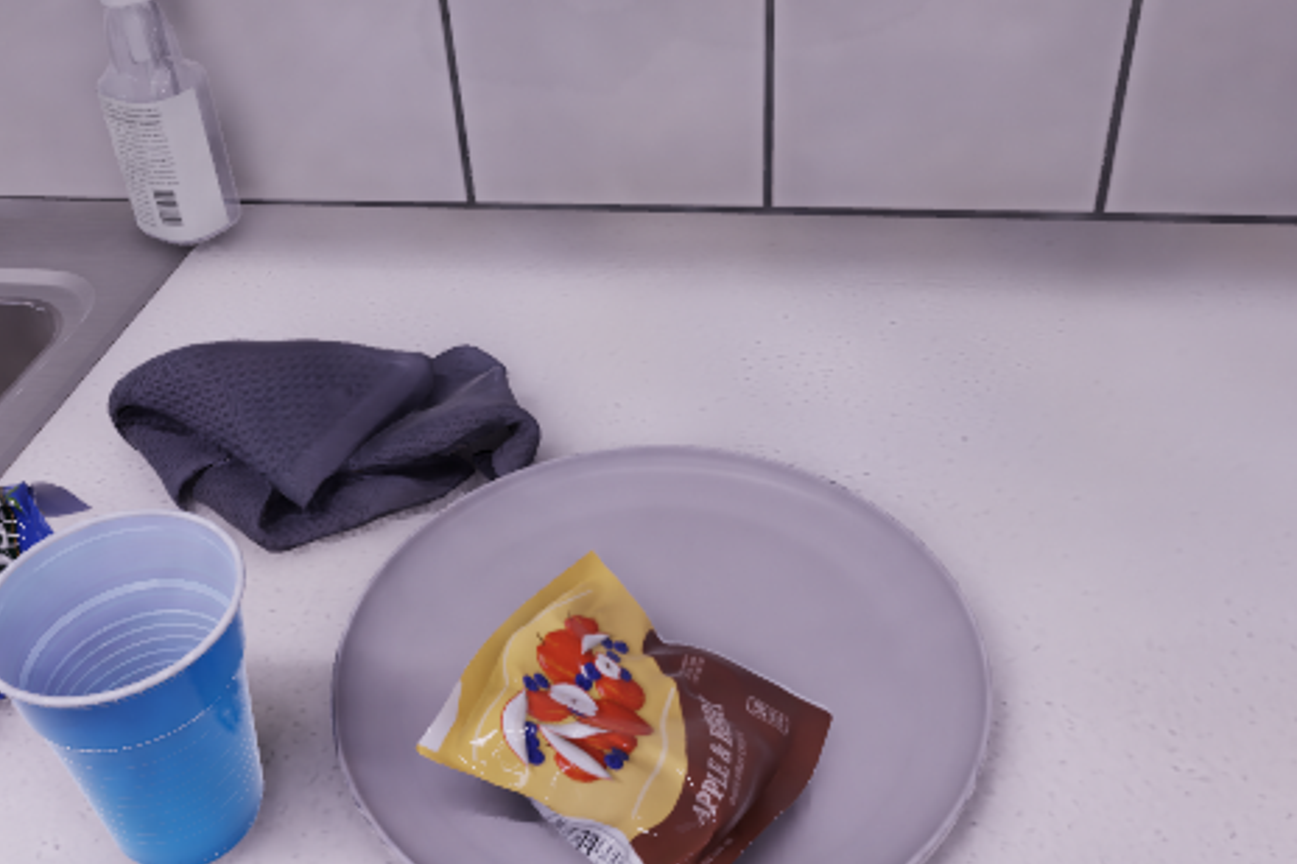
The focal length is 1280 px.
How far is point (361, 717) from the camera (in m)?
0.525
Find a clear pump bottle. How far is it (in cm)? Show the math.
Pixel: (163, 102)
Edge pixels: (133, 5), (192, 243)
Apparent size = √((192 − 133)² + (243 − 5)²) = 245 px
Actual size ≈ 15.9 cm
Distance from the camera = focal length × actual size / apparent size = 1280 × 15.9 / 245 = 83.1 cm
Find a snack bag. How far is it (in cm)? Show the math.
Pixel: (599, 694)
Edge pixels: (489, 640), (767, 827)
Apparent size = √((767 − 489)² + (827 − 640)²) = 335 px
Actual size ≈ 12.2 cm
Distance from the camera = focal length × actual size / apparent size = 1280 × 12.2 / 335 = 46.6 cm
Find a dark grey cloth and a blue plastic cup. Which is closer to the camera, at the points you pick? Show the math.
Dark grey cloth: pixel (325, 426), depth ≈ 63.3 cm
Blue plastic cup: pixel (129, 700), depth ≈ 40.8 cm
Comparison: 40.8 < 63.3
Closer: blue plastic cup
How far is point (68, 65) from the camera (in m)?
0.897
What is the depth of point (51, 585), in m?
0.468
